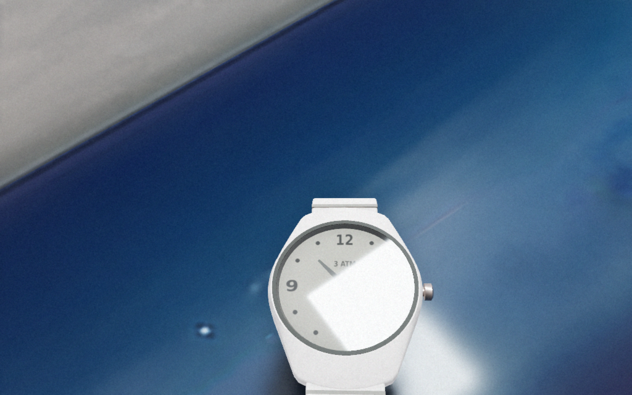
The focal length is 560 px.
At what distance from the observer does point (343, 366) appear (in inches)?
4.46

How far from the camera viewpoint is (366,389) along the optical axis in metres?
0.113

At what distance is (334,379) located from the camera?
4.46 inches

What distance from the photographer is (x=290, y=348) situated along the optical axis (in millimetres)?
116

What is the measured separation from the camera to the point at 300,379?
0.115 m

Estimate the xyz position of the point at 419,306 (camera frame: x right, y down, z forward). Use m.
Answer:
(0.022, 0.023, 0.120)

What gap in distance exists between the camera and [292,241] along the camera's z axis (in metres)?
0.128

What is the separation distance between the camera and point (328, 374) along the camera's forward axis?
0.372ft

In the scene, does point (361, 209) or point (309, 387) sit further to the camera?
point (361, 209)

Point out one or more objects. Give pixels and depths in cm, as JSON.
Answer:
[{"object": "white wristwatch", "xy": [330, 326], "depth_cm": 11.7}]

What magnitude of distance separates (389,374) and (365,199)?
0.146 feet

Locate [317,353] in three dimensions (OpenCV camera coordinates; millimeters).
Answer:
(0, 32, 114)

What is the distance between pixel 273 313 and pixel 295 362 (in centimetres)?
1.1

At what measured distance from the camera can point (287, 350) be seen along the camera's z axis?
0.116 metres

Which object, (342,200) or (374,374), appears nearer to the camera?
(374,374)

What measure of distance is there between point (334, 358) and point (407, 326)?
1.7 centimetres

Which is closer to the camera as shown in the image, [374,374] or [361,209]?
[374,374]
